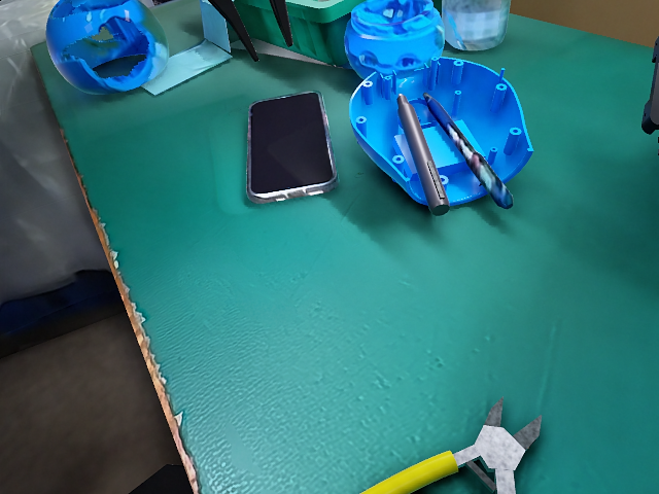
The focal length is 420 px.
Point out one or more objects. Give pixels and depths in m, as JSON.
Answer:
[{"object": "blue patterned pen", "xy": [469, 152], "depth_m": 0.332}, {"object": "yellow-handled pliers", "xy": [496, 452], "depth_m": 0.201}, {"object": "light blue paper sheet", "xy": [179, 68], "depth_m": 0.590}, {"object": "black smartphone", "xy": [279, 162], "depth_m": 0.389}]

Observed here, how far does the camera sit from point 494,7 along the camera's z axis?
18.50 inches

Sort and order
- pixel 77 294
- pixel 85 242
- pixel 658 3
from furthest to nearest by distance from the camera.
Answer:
pixel 77 294
pixel 85 242
pixel 658 3

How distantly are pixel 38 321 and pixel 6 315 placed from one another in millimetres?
94

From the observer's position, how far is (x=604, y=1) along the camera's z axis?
47.5 cm

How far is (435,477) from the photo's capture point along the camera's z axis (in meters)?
0.20

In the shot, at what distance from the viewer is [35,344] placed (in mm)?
1247

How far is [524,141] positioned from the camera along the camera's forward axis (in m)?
0.31

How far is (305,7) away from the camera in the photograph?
0.47 metres

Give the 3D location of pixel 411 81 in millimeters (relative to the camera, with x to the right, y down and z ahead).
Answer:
(76, -153, 391)

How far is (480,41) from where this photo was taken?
496 millimetres

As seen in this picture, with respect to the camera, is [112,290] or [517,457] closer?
[517,457]

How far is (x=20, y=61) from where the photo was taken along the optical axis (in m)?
0.79

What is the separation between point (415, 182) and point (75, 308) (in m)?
1.21

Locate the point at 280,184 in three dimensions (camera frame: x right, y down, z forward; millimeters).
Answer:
(-43, -54, 367)

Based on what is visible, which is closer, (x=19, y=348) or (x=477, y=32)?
(x=477, y=32)

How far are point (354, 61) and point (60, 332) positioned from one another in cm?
123.6

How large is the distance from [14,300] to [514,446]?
127.9 cm
